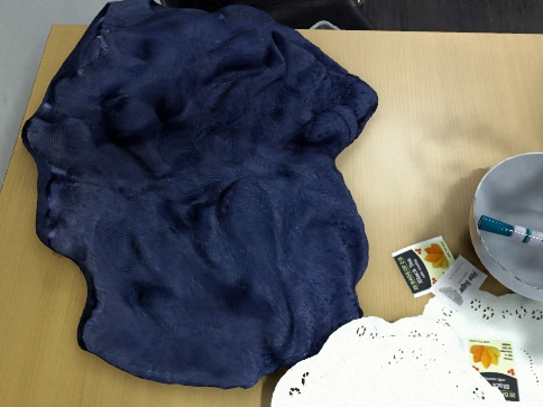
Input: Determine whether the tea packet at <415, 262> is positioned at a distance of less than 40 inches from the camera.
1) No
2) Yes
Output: 2
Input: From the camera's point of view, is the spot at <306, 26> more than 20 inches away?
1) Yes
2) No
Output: 1
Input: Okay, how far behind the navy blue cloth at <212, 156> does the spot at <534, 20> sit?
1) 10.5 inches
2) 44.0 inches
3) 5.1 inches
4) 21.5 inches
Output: 2
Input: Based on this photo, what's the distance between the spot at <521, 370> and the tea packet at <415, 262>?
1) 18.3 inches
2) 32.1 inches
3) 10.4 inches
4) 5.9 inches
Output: 4
